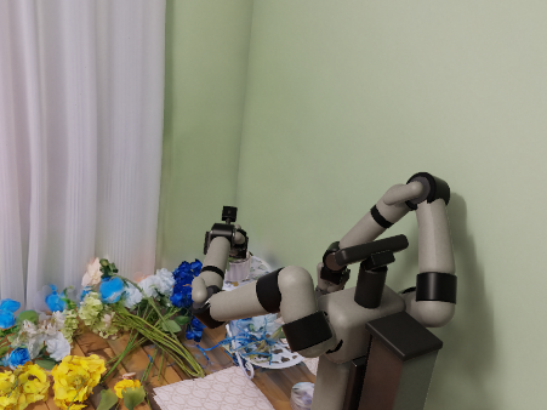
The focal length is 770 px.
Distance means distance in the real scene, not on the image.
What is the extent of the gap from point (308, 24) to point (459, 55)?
58.5 centimetres

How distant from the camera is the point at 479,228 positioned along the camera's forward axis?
178.0cm

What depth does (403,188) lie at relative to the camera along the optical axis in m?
1.738

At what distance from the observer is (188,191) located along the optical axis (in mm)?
2617

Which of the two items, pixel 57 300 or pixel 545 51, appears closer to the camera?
pixel 545 51

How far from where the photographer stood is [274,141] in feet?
8.082

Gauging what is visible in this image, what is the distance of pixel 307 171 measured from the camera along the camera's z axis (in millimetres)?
2335

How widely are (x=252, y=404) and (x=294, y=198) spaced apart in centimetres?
65.4

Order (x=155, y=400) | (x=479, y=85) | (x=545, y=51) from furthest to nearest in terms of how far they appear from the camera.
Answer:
1. (x=155, y=400)
2. (x=479, y=85)
3. (x=545, y=51)

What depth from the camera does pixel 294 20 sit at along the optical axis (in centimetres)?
226.5

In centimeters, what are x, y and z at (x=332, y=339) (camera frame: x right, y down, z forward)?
(12.6, 28.5, 164.0)

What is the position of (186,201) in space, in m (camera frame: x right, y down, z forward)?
(-0.299, -0.010, 2.632)

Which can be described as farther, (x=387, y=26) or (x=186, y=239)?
(x=186, y=239)

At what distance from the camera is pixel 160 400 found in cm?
212.5

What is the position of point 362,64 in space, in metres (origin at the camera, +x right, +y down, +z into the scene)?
(0.232, -0.367, 2.039)

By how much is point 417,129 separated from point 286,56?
591mm

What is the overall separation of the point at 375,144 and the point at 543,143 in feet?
1.756

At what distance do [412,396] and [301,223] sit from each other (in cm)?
88.2

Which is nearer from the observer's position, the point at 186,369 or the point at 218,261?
the point at 218,261

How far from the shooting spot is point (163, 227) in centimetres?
262.6

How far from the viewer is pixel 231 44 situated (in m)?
2.456

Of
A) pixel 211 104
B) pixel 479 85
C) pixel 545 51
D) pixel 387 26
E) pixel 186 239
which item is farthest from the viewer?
pixel 186 239

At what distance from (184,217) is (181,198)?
8.0 centimetres
